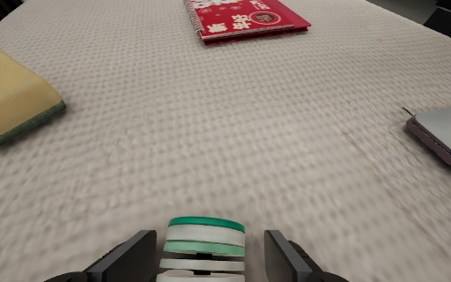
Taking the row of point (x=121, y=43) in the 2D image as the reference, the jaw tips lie below it.
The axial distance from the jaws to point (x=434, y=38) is 0.148 m.
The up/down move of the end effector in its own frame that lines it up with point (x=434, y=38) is 0.238 m up.
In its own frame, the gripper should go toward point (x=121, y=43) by 0.143 m left and 0.217 m up.
